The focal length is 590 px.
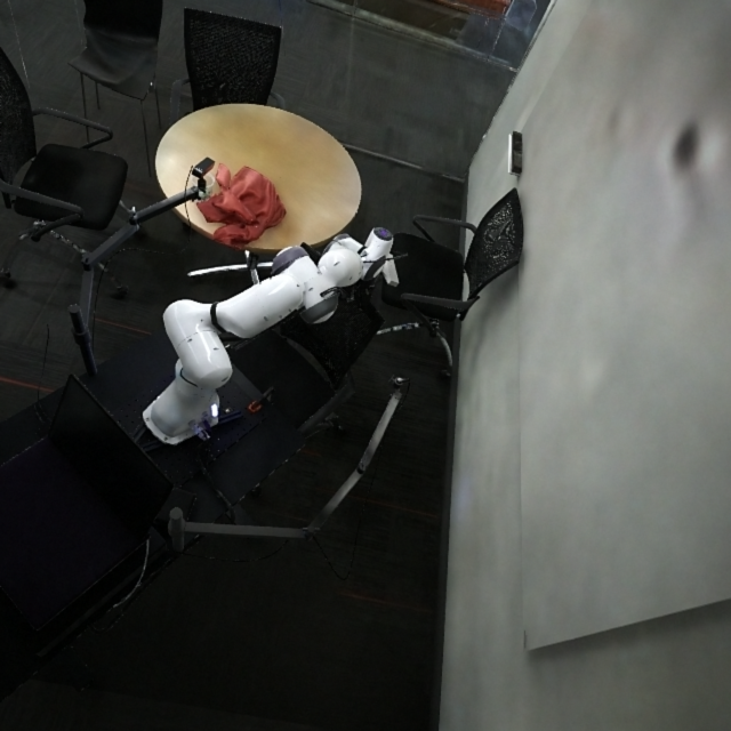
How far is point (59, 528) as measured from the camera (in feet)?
4.57

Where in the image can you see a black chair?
(425, 294)

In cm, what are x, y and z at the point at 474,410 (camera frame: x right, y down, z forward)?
(50.9, 21.0, 274.8)

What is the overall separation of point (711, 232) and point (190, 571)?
218.2cm

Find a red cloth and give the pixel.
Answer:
(256, 195)

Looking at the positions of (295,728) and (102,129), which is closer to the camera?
(295,728)

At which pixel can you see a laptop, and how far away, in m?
[75,529], 1.400 m

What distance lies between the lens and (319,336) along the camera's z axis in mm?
2387

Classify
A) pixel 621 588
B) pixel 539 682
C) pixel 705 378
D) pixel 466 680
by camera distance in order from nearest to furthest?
pixel 705 378
pixel 621 588
pixel 539 682
pixel 466 680

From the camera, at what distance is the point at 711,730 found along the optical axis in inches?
41.92

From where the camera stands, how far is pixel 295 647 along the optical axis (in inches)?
93.44

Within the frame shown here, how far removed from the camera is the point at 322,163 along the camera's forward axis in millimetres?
2799

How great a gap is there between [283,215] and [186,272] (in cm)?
89.1

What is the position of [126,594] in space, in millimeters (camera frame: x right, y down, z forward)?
(-614, 587, 1511)

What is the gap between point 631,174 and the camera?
178.8 centimetres

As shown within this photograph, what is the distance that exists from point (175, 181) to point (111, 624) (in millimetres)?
1766

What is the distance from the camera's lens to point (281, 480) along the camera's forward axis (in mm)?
2717

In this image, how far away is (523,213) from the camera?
8.733ft

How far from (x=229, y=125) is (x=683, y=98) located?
76.89 inches

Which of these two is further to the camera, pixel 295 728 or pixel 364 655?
pixel 364 655
